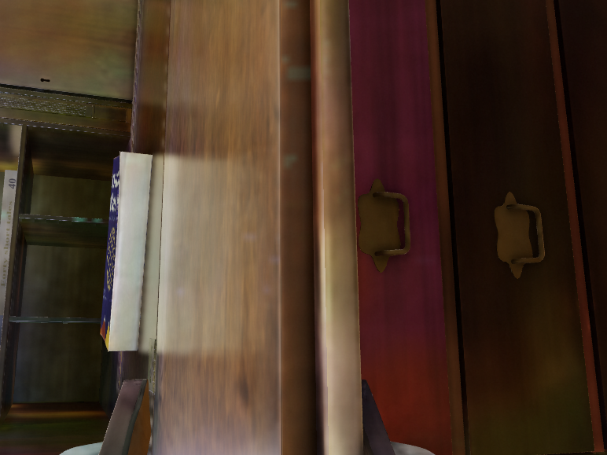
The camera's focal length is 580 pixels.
Measured from the camera, the farther of the desk drawer located at 502,394 and the spot at pixel 419,453 is the desk drawer located at 502,394.
Depth comparison of the dark blue book located at 123,268 and the small cabinet door located at 64,38: the farther is the small cabinet door.
Taking depth into account, the desk drawer located at 502,394 and the dark blue book located at 123,268 are 38.0 cm apart.
